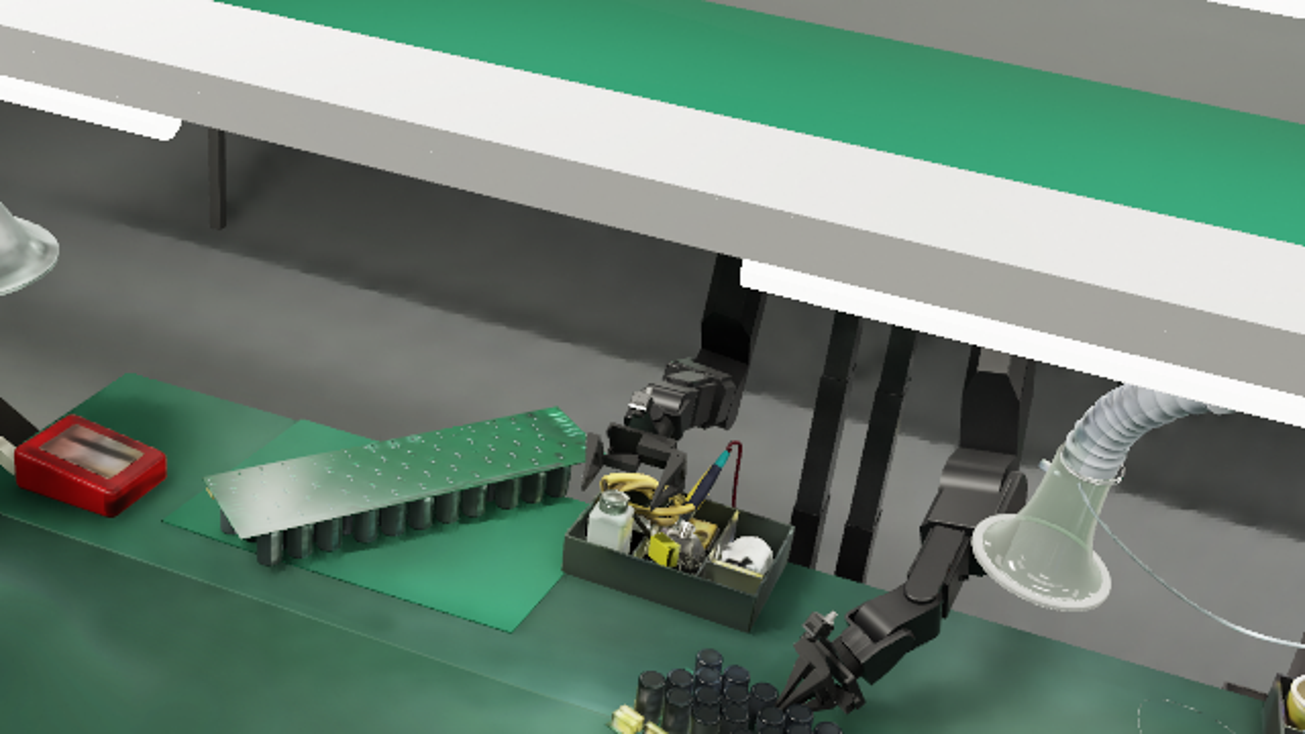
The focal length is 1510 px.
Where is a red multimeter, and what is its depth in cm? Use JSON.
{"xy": [54, 457], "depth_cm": 219.0}
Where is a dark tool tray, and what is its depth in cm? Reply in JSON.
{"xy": [667, 588], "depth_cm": 213.4}
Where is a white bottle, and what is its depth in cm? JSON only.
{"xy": [618, 535], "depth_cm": 213.7}
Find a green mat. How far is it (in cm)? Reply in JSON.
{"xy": [486, 571], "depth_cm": 216.8}
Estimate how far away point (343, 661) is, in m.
1.96
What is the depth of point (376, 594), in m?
2.10
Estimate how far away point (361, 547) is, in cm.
218.4
